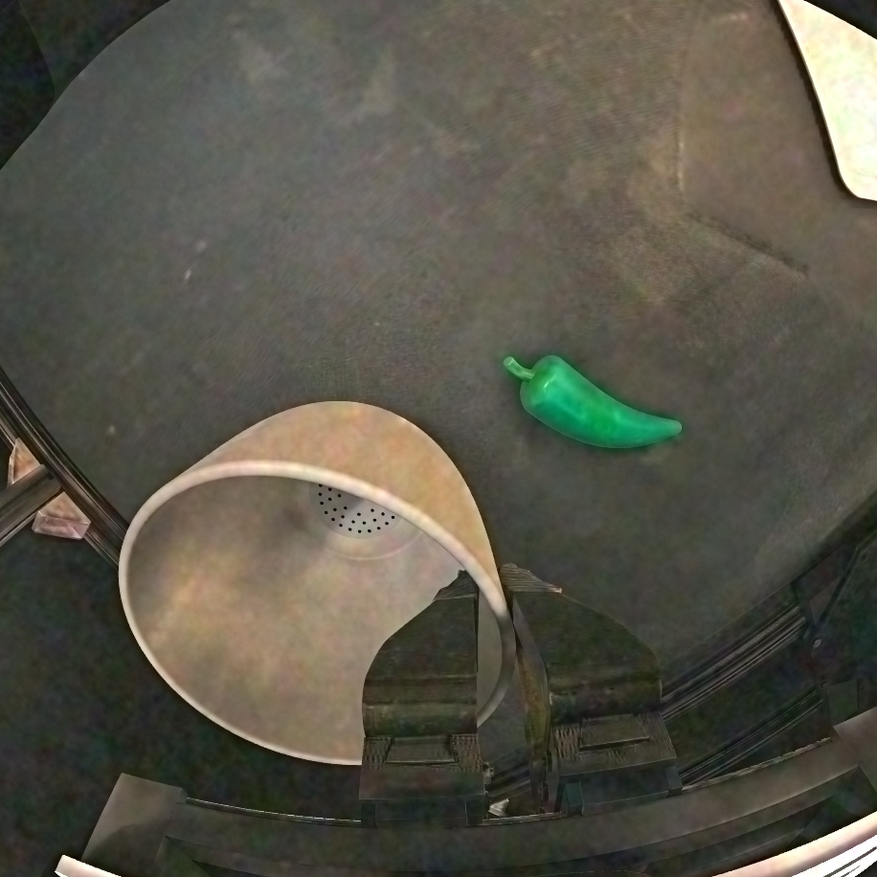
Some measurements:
**Question:** Verify: TCP axis passes within 4 centimetres of the green pepper.
**Answer:** no

**Question:** Would a 4.7 centimetres advance of the TCP along its approach vector fall short of the green pepper?
**Answer:** yes

